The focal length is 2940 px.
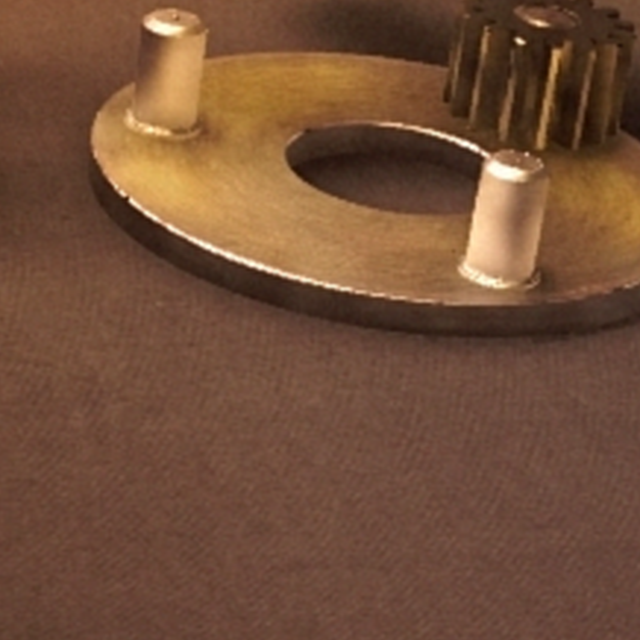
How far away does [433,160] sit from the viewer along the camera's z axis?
68.6 centimetres

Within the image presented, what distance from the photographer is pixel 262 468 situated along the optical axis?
544 mm

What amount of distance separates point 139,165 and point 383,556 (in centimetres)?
15.1

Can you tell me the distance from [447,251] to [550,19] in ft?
0.293

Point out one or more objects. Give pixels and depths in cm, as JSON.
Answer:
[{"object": "metal carrier plate", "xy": [192, 113], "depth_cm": 66.0}]

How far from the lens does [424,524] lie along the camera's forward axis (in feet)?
1.749

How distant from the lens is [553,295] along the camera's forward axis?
2.004ft

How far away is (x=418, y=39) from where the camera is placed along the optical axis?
761 millimetres

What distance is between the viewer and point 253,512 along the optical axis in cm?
52.9

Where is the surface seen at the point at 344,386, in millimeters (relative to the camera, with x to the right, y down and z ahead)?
(5, 13, 578)

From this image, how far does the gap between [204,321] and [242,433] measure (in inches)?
1.83

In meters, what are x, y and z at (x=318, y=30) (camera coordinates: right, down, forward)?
(0.000, -0.074, 0.756)

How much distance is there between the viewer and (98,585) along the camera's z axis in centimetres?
49.9

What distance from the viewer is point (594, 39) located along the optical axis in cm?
68.0
